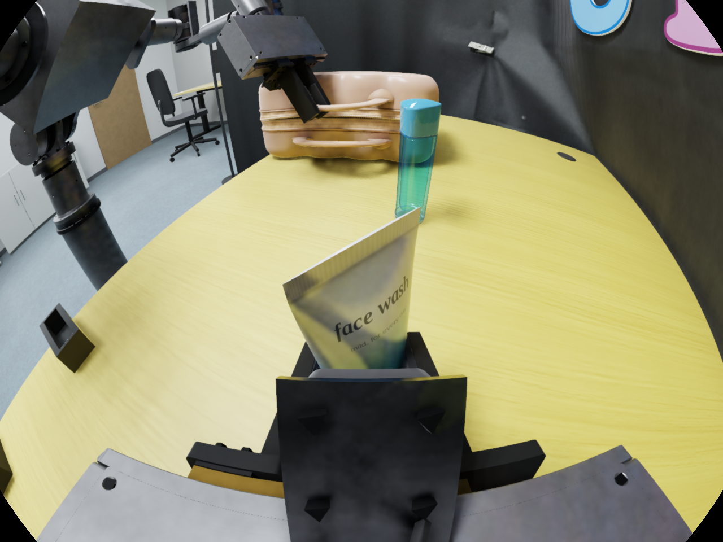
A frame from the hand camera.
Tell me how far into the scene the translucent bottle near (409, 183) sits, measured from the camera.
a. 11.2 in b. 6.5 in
a
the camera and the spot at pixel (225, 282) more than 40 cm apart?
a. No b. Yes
a
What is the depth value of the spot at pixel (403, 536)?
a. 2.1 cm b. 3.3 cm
b
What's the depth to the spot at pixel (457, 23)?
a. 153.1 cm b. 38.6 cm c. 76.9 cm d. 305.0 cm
c
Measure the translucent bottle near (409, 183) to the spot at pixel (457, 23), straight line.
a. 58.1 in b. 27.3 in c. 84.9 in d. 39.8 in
d
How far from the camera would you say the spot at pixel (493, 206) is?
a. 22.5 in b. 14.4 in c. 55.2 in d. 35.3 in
b
